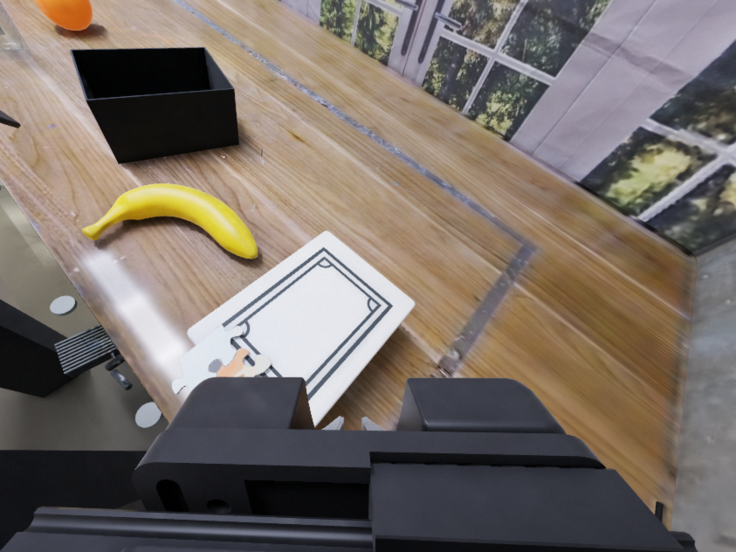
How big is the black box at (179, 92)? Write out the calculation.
Real size ≈ 16.3 cm
Opposite edges: (90, 107), (232, 84)
Size in the image = √((232 - 90)² + (107 - 84)²) = 144 px
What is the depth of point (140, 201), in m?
0.300
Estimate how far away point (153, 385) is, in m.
0.238
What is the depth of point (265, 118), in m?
0.471
